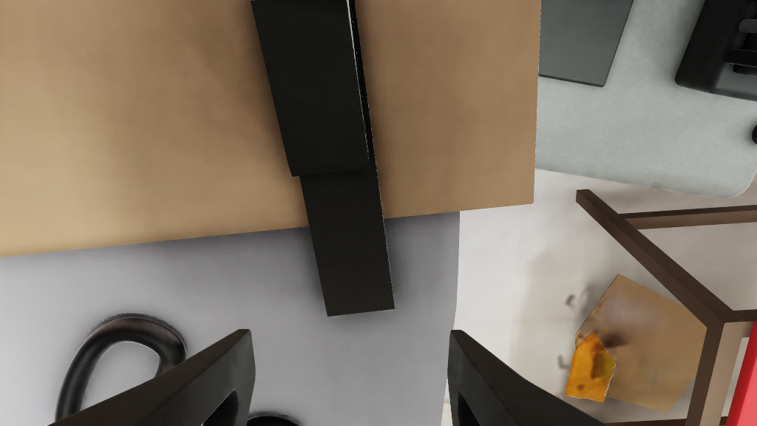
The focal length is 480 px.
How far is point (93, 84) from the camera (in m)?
0.142
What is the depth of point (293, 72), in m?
0.131
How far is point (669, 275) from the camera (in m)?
0.631
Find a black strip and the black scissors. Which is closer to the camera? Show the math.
Black strip: at (318, 112), depth ≈ 13.6 cm
Black scissors: at (66, 407), depth ≈ 18.7 cm
Compare the depths: 13.6 < 18.7
Closer to the camera: black strip
